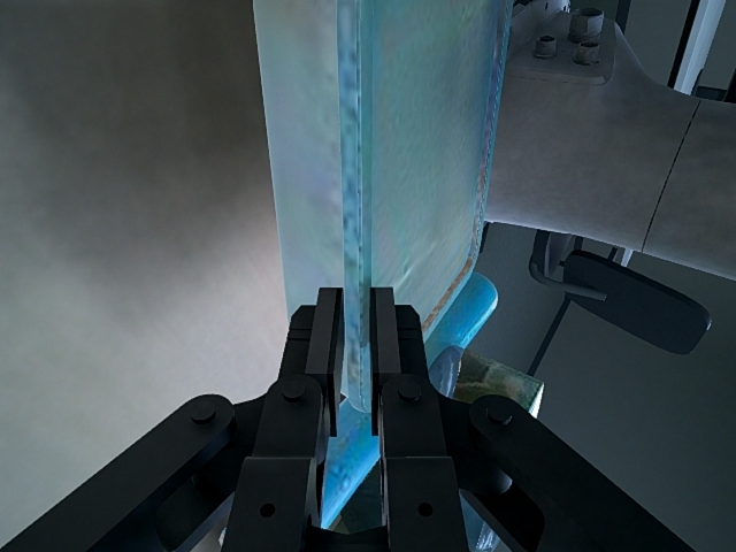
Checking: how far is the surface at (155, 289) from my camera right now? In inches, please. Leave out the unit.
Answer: 8.0
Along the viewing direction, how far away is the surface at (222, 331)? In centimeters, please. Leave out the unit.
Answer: 24.4
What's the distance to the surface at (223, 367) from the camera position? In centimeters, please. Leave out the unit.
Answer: 25.3
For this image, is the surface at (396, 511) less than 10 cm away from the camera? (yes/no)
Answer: Yes.
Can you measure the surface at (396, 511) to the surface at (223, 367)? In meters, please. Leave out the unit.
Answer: 0.185
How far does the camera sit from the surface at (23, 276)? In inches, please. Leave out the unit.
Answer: 6.3
